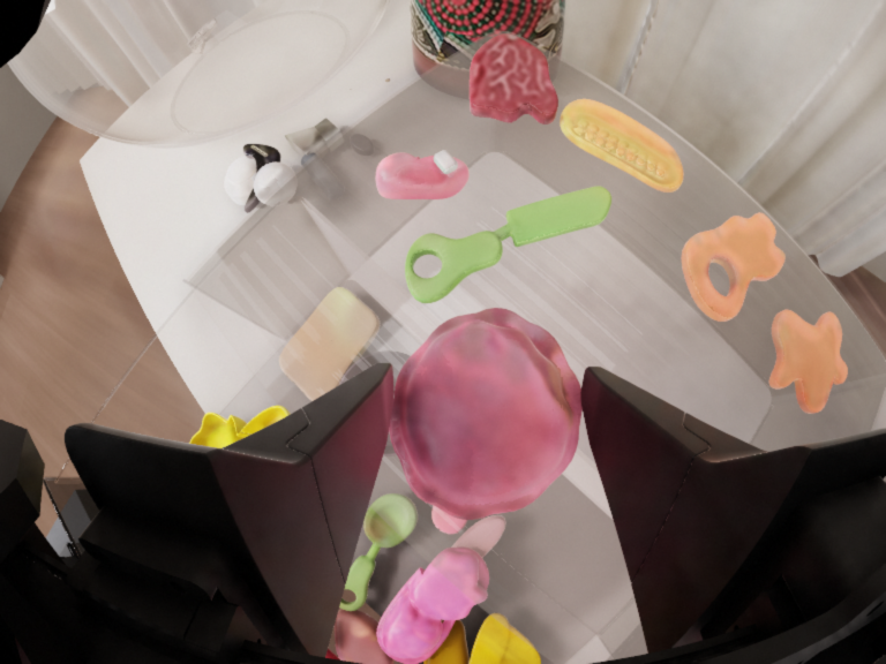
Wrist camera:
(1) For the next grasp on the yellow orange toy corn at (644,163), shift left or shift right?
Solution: right
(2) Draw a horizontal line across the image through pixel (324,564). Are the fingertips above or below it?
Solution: above
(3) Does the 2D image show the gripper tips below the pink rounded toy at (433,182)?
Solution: yes
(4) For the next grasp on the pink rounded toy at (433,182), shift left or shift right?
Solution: left
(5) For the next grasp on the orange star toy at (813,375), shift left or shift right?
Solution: right
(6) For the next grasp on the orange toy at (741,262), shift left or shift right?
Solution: right
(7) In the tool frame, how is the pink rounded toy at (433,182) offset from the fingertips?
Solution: left by 19 mm; up by 48 mm; forward by 81 mm
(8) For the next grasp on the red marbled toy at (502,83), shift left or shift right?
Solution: right
